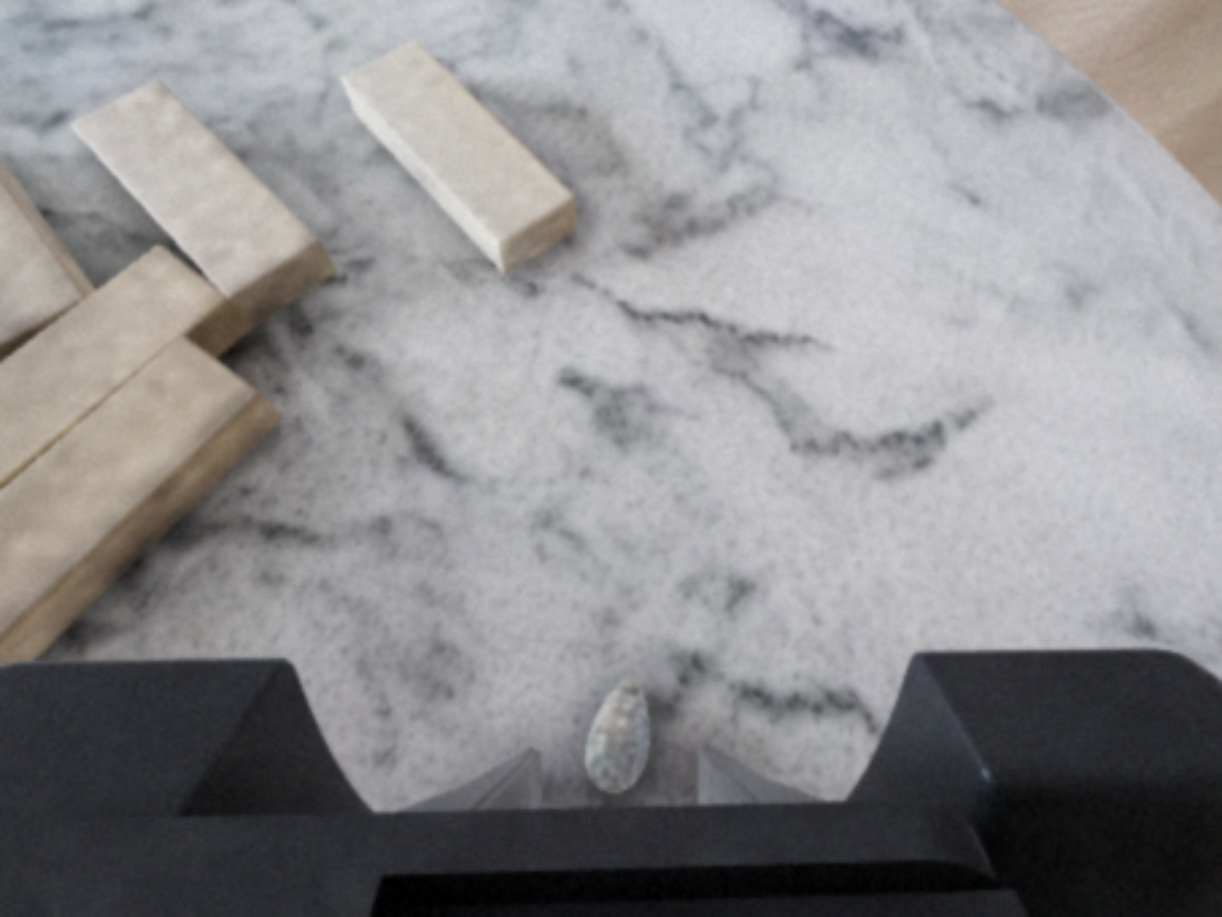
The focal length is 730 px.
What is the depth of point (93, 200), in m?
0.200
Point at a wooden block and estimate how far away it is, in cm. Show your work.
Location: (84, 494)
Endpoints: (30, 464), (123, 573)
Size in pixels = √((123 − 30)² + (573 − 464)²) = 143 px
True size ≈ 3.0 cm
Distance from the camera = focal length × true size / size in pixels = 730 × 3.0 / 143 = 15.3 cm
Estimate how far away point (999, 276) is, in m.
0.211
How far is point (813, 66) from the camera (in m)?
0.244
